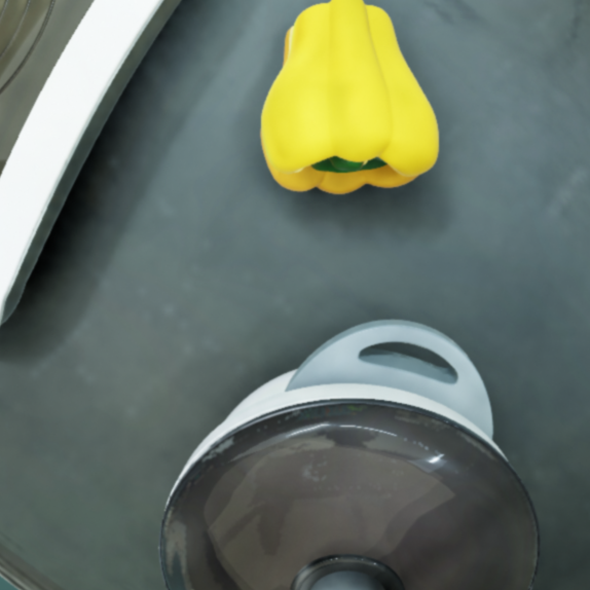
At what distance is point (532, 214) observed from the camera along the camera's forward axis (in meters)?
0.17

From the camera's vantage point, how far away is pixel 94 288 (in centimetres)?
19.5

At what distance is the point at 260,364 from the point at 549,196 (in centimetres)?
12.1

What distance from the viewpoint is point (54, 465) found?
21.3cm

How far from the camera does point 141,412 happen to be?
0.667 feet

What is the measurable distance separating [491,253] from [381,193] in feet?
0.14

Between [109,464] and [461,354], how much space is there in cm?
15.3

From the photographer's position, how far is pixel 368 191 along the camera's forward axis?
0.589 ft

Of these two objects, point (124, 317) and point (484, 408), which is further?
point (124, 317)

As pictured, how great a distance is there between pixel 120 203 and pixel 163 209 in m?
0.02

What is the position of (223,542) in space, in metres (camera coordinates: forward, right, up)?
(0.133, -0.020, -0.066)

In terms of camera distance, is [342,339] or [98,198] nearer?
[342,339]

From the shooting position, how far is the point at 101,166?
0.612ft

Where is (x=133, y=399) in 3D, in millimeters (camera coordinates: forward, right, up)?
(202, -64, -40)

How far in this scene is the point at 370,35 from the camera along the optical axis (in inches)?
5.49

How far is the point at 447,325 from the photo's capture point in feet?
0.61
